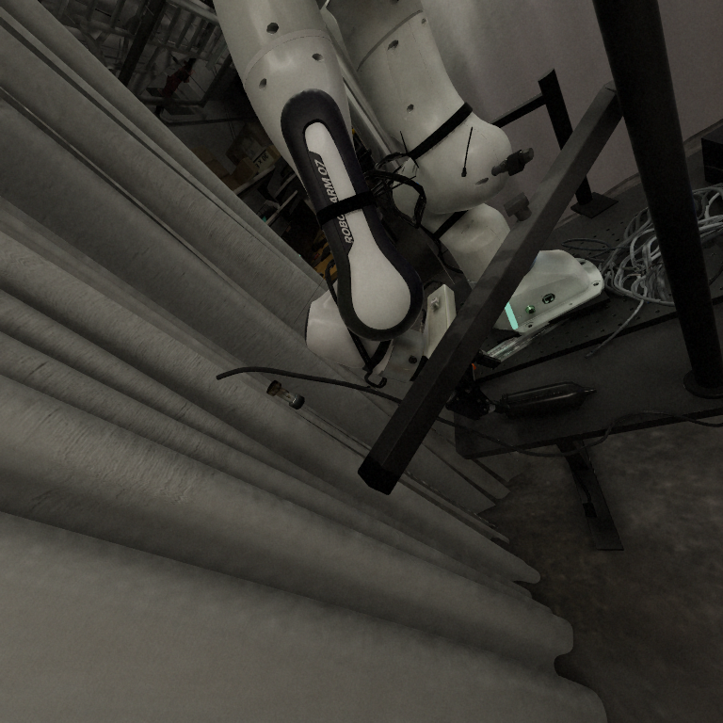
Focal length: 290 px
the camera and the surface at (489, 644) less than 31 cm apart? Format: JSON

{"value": false}

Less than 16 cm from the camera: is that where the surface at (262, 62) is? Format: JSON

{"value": false}

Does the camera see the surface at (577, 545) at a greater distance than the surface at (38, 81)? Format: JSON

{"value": true}

